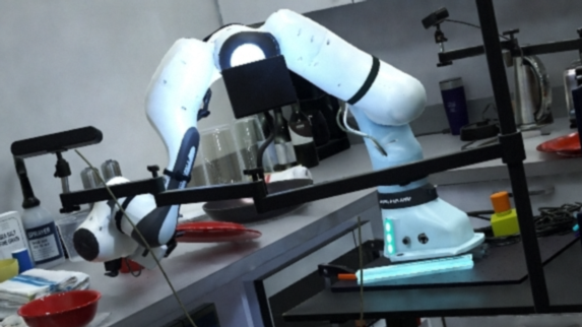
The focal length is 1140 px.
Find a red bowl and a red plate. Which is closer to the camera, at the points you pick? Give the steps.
Red bowl: at (52, 322), depth ≈ 220.1 cm
Red plate: at (238, 234), depth ≈ 276.6 cm
Compare the depths: 220.1 < 276.6
Closer to the camera: red bowl
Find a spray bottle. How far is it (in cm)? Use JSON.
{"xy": [34, 227], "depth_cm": 301.0}
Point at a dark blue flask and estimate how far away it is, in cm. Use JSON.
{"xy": [451, 89], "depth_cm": 367.5}
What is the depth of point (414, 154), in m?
2.390
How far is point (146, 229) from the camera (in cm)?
226.2
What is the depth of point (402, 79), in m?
2.292
